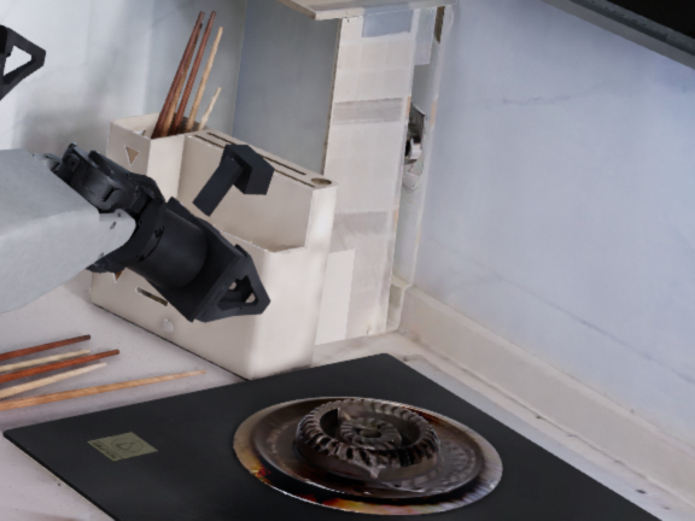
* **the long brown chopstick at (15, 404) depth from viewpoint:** 2.57 meters
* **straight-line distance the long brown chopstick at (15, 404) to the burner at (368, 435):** 0.30 meters
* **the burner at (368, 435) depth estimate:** 2.55 meters
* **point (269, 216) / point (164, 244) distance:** 0.30 meters
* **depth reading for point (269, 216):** 2.69 meters
